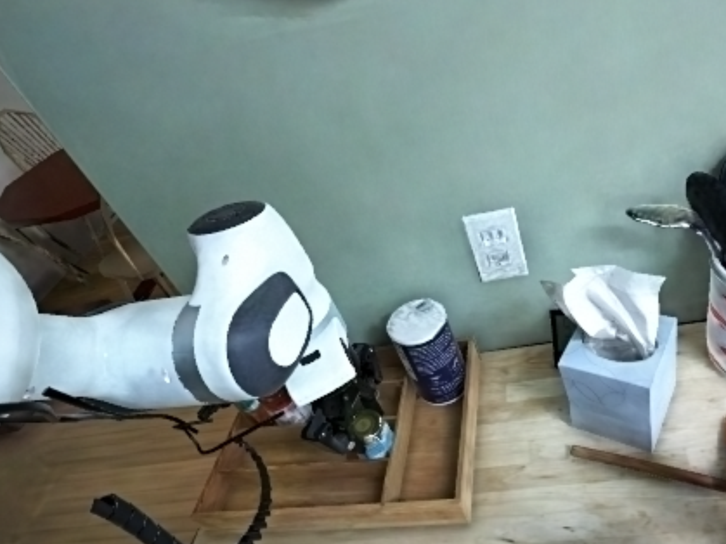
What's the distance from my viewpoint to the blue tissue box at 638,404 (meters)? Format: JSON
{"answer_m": 0.547}

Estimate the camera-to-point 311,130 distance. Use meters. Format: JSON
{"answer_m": 0.637}

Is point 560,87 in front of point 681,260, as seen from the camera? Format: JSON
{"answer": true}

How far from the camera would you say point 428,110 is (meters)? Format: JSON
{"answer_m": 0.590}

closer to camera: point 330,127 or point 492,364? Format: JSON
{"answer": "point 330,127"}

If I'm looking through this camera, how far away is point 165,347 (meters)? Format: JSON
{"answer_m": 0.451}

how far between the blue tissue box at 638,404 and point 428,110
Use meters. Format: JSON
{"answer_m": 0.408}

